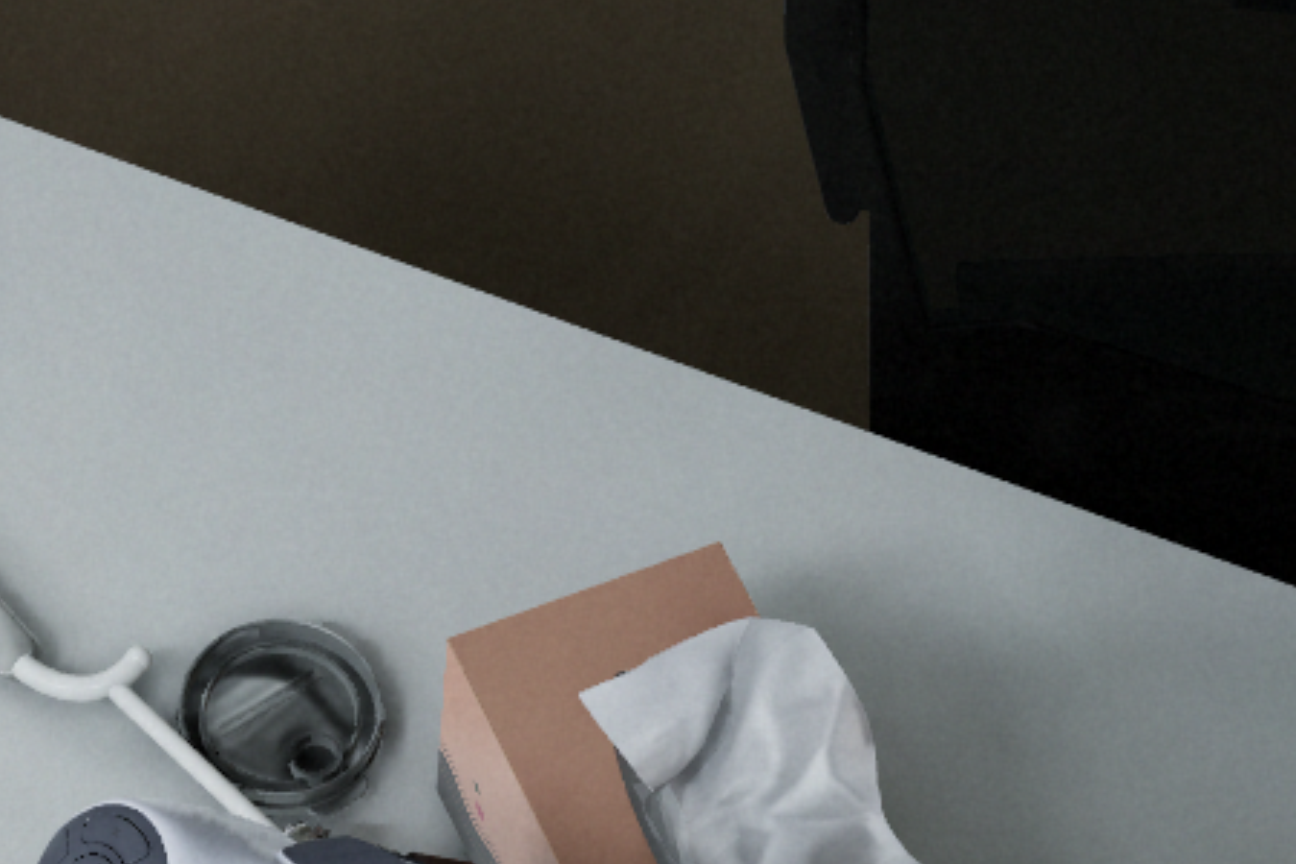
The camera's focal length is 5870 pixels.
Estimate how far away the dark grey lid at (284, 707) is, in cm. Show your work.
Actual size ≈ 8.9 cm
Endpoints: (216, 639), (368, 791)
Apparent size = √((368 - 216)² + (791 - 639)²) = 215 px
Depth = focal length · actual size / apparent size = 5870 · 8.9 / 215 = 243.0 cm
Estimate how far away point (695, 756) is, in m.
2.204
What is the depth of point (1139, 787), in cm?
235.9
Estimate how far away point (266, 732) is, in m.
2.363
